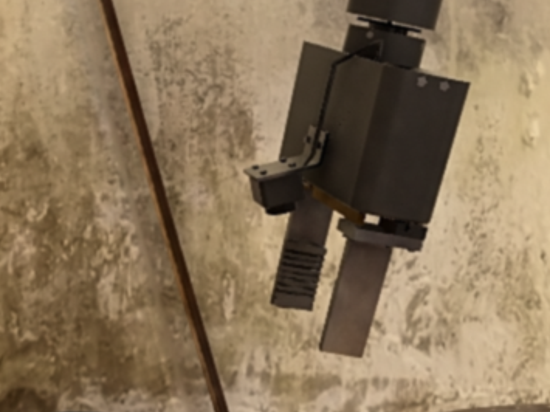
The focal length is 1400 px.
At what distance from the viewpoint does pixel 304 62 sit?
80.9cm

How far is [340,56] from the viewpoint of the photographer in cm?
75.6

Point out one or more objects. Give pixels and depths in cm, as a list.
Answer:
- thin brown rod (110, 27): 103.8 cm

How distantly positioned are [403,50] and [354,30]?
2.8 cm

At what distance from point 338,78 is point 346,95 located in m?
0.02

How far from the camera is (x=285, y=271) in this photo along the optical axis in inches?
32.22

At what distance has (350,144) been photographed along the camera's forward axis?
2.366 ft

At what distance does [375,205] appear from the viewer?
0.70m

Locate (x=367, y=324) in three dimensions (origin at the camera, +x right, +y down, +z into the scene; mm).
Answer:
(48, 62, 741)

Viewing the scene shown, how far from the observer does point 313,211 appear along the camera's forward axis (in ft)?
2.68

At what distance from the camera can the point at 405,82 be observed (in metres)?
0.69

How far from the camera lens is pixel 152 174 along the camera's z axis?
1064 millimetres

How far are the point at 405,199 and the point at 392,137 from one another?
1.27 inches

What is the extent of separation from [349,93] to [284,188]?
0.06 meters

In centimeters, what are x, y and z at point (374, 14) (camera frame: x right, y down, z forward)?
(5.0, -9.9, 73.9)
